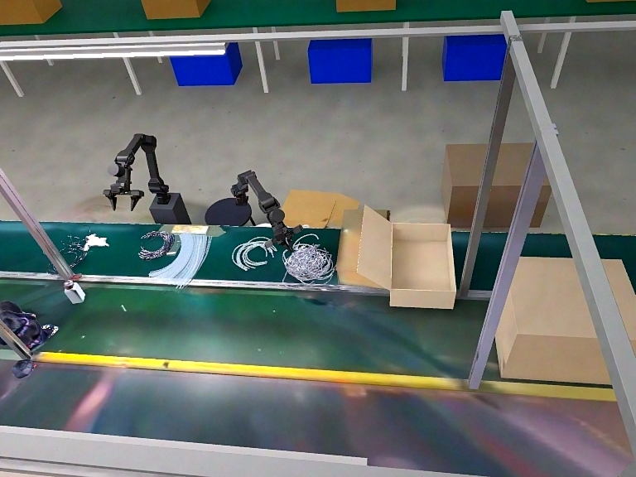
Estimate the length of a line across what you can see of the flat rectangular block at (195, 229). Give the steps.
Physical span ≈ 36.4 cm
Opposite edges: (160, 228), (225, 231)
Span in pixels = √((225 - 160)² + (231 - 228)²) = 65 px
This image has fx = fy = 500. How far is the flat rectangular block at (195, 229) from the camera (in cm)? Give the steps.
Depth = focal length · physical span / span in pixels = 500 · 36.4 / 65 = 280.0 cm
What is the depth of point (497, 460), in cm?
173.2
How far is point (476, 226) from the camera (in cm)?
187.7
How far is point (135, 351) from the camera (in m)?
2.167
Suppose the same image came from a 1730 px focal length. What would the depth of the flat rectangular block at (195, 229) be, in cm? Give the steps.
Depth = focal length · physical span / span in pixels = 1730 · 36.4 / 65 = 968.8 cm
